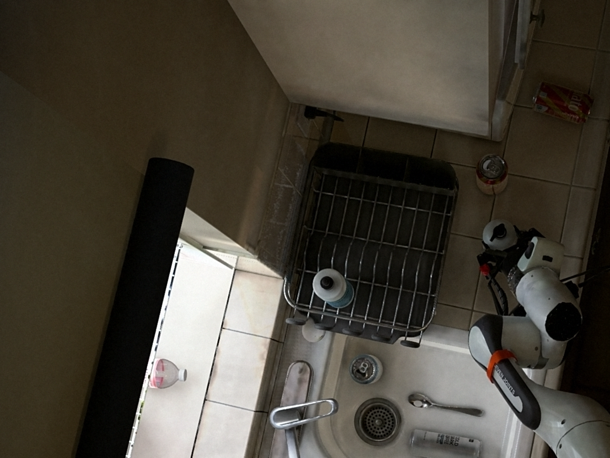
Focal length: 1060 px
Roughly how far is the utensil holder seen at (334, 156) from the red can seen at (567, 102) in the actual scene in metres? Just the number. 0.51
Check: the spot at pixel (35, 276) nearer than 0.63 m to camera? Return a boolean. false
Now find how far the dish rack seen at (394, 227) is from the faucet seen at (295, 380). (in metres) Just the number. 0.39
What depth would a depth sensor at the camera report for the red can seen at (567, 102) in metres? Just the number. 2.24
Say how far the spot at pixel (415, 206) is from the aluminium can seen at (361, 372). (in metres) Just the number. 0.39
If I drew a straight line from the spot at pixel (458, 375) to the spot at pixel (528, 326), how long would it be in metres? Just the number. 0.52
